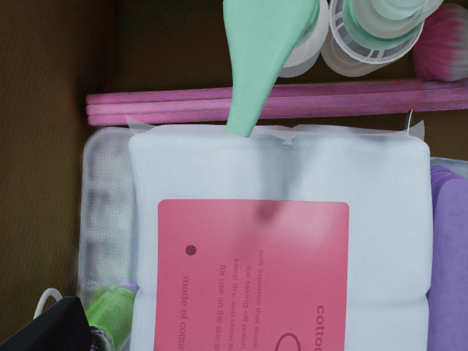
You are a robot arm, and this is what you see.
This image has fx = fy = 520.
> gripper has to go right for the pink strip at [353, 103]? Return a boolean.
True
> So is the spot at [114, 26] left of the fingers, or right of them?
Left.
> Ignoring left-right and up-down, how far ahead of the fingers along the tool axis is the pink strip at [353, 103] (cm)?
Approx. 10.6 centimeters.
> What is the depth value of the spot at [114, 26] (cm)?
Approx. 22.2 centimeters.
> Tell me whether the jaws would still fall short of the spot at [194, 285] once pushed 8 centimeters along their axis. Return a boolean.
False
> Is the spot at [194, 285] within 2 centimeters of the gripper's line of approach? Return a boolean.
False
